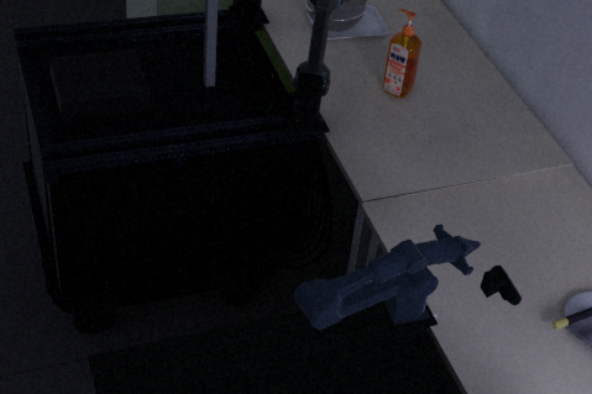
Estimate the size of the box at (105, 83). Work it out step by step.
Actual size ≈ 26.9 cm
Opposite edges: (54, 89), (145, 79)
Size in the image = √((145 − 54)² + (89 − 79)²) = 92 px
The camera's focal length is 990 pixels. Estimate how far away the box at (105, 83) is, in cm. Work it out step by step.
Depth = focal length × actual size ÷ size in the image = 990 × 26.9 ÷ 92 = 289.5 cm
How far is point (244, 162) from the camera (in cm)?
295.0
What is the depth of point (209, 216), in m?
3.049
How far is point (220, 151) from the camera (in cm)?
289.1
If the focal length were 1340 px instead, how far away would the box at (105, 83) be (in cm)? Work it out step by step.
Depth = focal length × actual size ÷ size in the image = 1340 × 26.9 ÷ 92 = 391.8 cm
